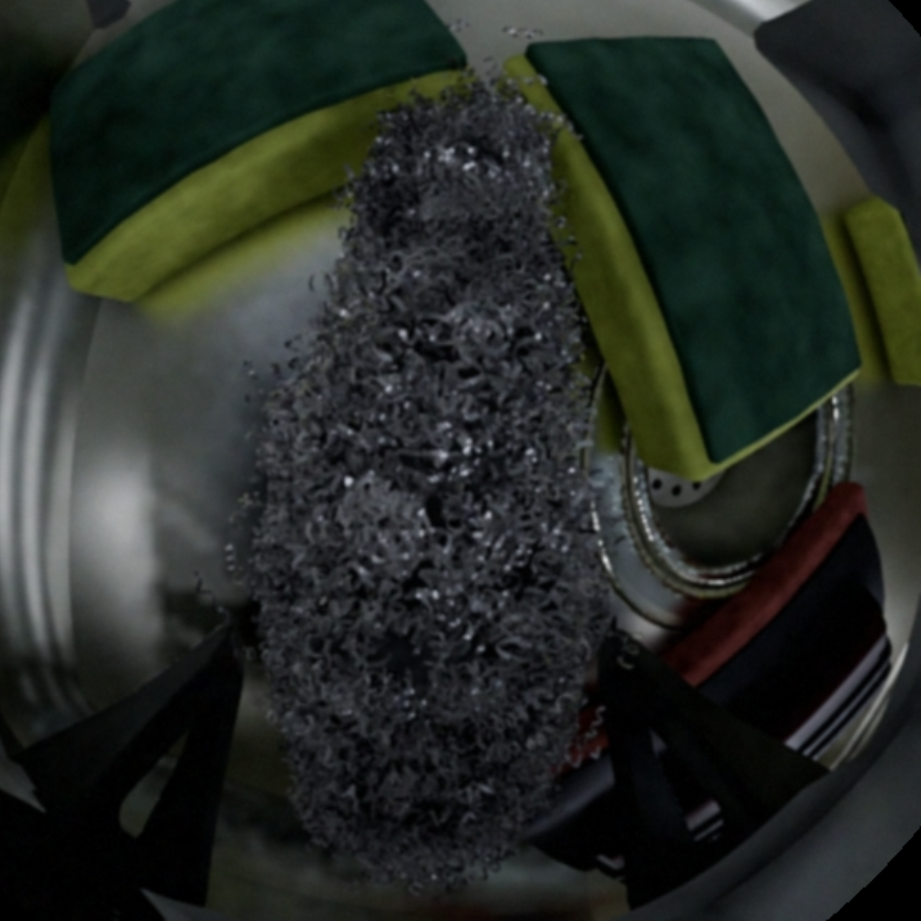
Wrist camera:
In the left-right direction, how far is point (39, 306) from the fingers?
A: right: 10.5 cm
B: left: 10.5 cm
B
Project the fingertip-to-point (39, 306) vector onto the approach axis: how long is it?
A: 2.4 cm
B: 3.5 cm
A
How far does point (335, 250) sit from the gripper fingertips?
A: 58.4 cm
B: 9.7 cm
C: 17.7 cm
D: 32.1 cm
B
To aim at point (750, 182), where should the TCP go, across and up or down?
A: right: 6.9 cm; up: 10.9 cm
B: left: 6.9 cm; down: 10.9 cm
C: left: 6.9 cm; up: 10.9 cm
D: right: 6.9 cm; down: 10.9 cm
A
